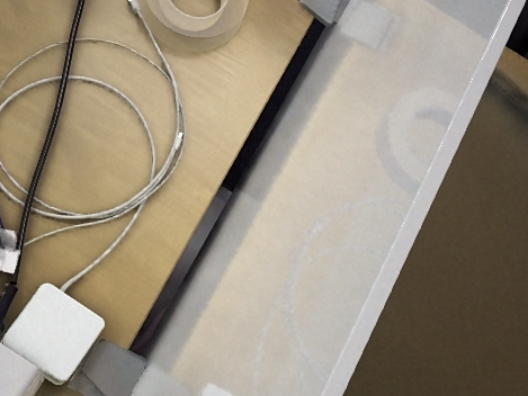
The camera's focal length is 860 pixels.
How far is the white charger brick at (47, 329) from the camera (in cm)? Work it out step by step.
True size ≈ 7.8 cm
Endpoints: (21, 311), (84, 355)
Size in pixels = √((84 − 21)² + (355 − 311)²) = 77 px
Depth = focal length × true size / size in pixels = 860 × 7.8 / 77 = 87.1 cm
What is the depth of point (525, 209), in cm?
107.8
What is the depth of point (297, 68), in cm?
200.4
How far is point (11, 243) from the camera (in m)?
0.907
